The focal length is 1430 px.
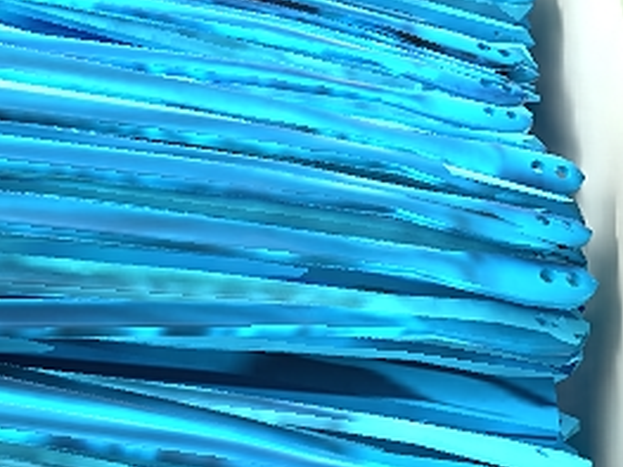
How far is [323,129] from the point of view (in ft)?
0.86

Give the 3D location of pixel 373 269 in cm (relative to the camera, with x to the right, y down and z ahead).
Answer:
(1.1, 0.6, 24.5)

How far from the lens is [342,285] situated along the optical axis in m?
0.26

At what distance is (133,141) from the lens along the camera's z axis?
0.826 feet

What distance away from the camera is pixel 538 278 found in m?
0.25

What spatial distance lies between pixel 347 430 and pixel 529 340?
38 mm

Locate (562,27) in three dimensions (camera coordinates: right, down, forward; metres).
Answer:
(0.065, -0.054, 0.370)

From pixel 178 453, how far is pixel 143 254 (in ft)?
0.15

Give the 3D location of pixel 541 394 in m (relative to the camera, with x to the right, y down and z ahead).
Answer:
(0.043, 0.030, 0.267)

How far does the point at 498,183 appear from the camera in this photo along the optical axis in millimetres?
265

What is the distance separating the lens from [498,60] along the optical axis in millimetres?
344

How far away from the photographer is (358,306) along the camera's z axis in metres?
0.25

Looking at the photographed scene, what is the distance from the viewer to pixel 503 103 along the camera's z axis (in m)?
0.33

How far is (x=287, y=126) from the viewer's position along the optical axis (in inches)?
10.34
